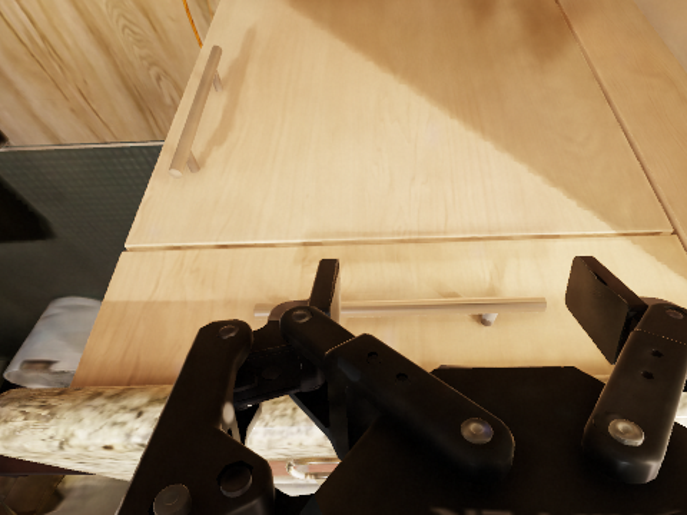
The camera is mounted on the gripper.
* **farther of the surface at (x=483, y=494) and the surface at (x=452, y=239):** surface at (x=452, y=239)
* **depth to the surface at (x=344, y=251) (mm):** 348
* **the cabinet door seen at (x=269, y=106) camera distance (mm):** 463
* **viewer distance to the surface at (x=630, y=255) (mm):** 321
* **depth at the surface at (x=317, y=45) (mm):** 525
